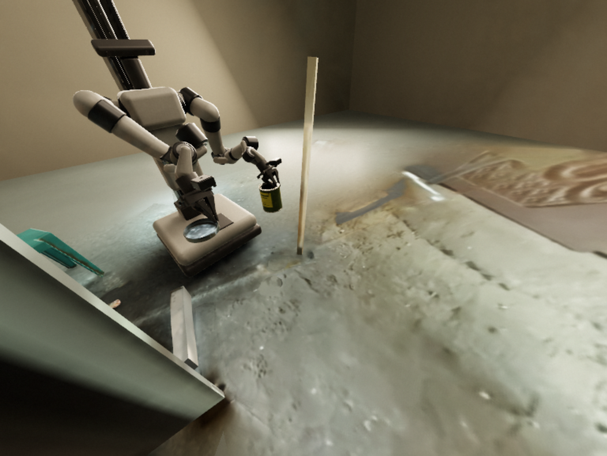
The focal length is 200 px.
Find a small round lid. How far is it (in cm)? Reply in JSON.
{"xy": [196, 228], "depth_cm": 57.7}
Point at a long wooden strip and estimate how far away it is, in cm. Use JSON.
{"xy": [307, 144], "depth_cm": 84.1}
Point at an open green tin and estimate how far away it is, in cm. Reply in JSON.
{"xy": [273, 196], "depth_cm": 96.2}
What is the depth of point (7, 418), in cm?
29.1
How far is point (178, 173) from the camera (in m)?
0.520
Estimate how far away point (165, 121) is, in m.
0.826
